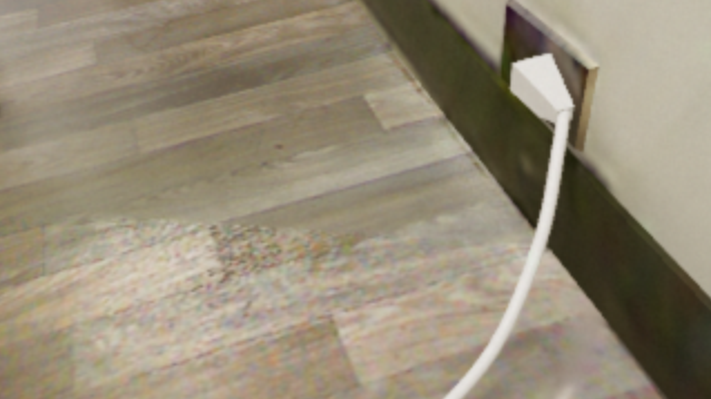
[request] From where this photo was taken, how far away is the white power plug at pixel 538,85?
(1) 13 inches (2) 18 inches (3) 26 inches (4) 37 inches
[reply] (2) 18 inches
